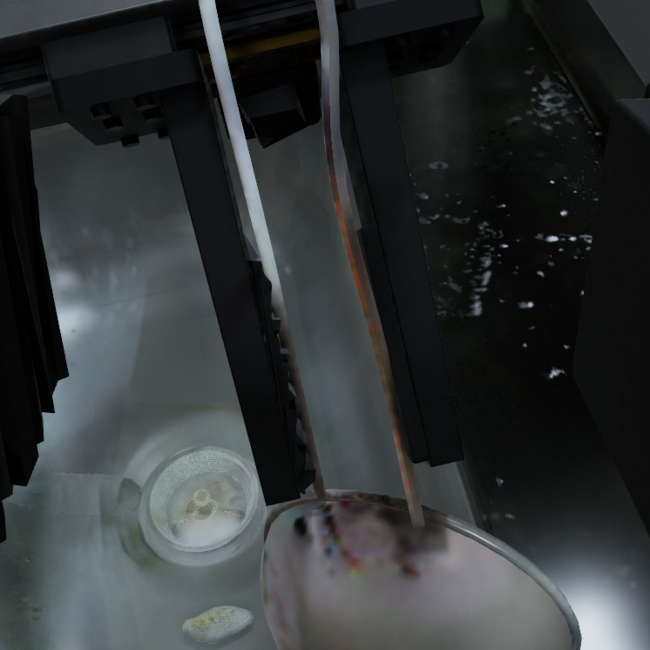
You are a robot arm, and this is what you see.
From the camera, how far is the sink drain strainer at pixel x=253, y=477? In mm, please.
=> The sink drain strainer at pixel x=253, y=477 sits about 591 mm away.
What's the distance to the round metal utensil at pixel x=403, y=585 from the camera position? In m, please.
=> Maybe 0.189 m.
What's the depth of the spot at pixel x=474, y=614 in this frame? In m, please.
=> Depth: 0.188 m.
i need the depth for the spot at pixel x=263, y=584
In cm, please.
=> About 21.4 cm from the camera.
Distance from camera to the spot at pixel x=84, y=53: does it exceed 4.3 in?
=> Yep.
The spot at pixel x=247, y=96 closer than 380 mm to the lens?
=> Yep.
